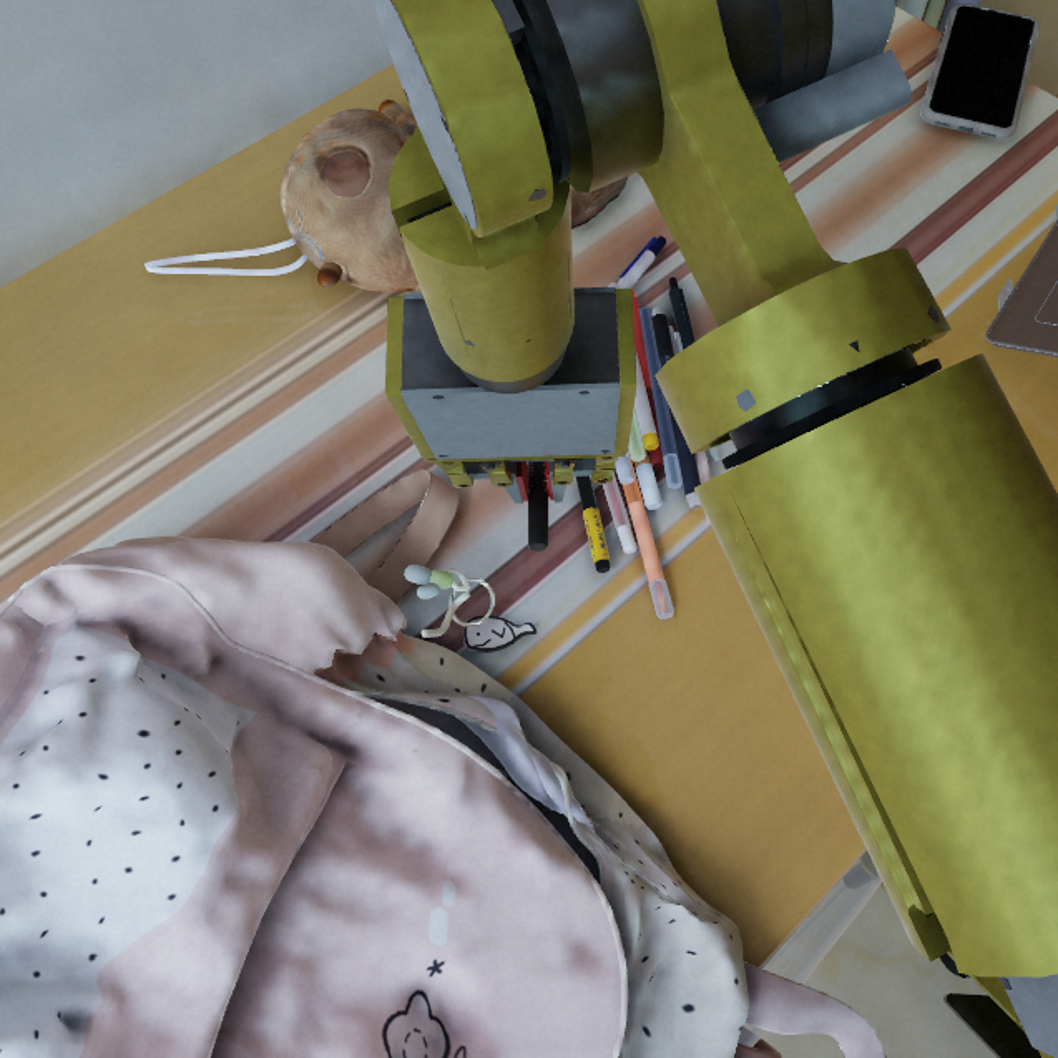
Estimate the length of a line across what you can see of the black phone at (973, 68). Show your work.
True size ≈ 7.4 cm
Edges: (935, 59), (1027, 81)
Size in the image = √((1027 − 935)² + (81 − 59)²) = 95 px
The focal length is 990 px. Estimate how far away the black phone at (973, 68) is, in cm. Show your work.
Depth = focal length × true size / size in the image = 990 × 7.4 / 95 = 77.1 cm
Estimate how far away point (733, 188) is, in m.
0.200
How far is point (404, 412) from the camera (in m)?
0.377
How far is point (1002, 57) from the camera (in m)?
0.818
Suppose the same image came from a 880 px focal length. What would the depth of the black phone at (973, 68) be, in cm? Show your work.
Depth = focal length × true size / size in the image = 880 × 7.4 / 95 = 68.5 cm
